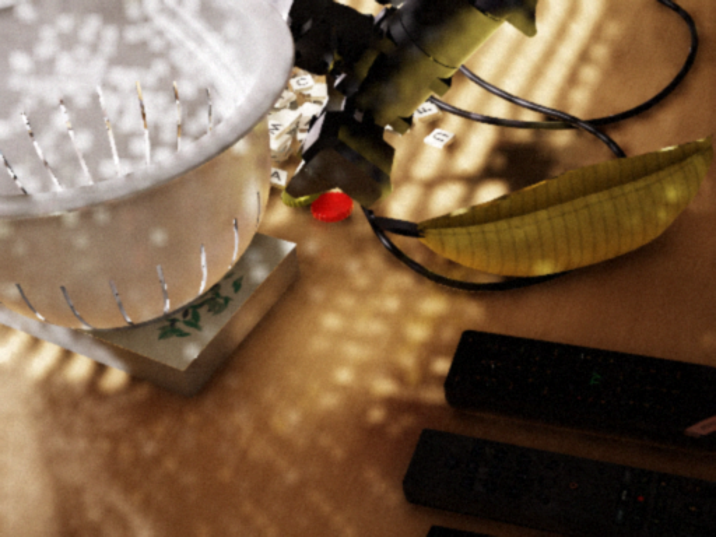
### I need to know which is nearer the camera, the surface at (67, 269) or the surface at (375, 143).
The surface at (67, 269).

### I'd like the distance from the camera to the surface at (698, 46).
0.983 metres.

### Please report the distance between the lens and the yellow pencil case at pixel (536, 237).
0.747 metres.

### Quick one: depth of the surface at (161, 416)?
0.725 metres.

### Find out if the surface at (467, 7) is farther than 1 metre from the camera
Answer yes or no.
No.

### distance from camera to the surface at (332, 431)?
0.700 metres.

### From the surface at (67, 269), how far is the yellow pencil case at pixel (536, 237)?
0.296 metres.

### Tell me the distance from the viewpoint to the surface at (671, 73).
0.957 metres.

